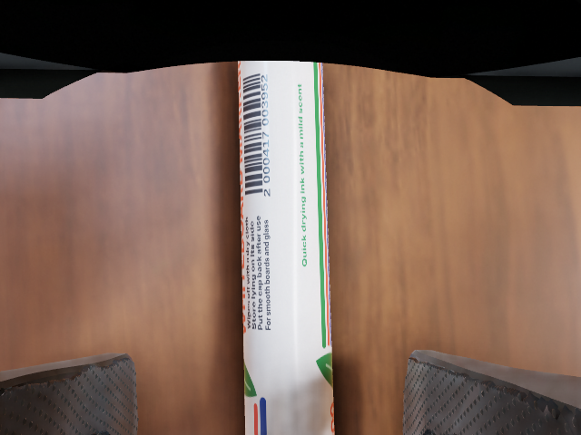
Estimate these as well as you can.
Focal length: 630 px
- Estimate the camera's range to the white marker at <300, 367>. [meters] Digits only.
= 0.105
- Find the distance between pixel <199, 67> and the camera. [meters] Digits only.
= 0.129
- which is deeper pixel <64, 136> or pixel <309, 178>
= pixel <64, 136>
- How far away does pixel <211, 226> sit from the point where this was shot (meters)? Digits only.
= 0.126
- What is the depth value of pixel <263, 203> (meters)? Digits only.
= 0.108
- Quick check: how far is the white marker at <300, 367> from pixel <576, 198> (meters)? Digits only.
= 0.059
- Taking 0.051 meters as the threshold, is pixel <541, 232> beyond it from the camera? Reply YES or NO.
= YES
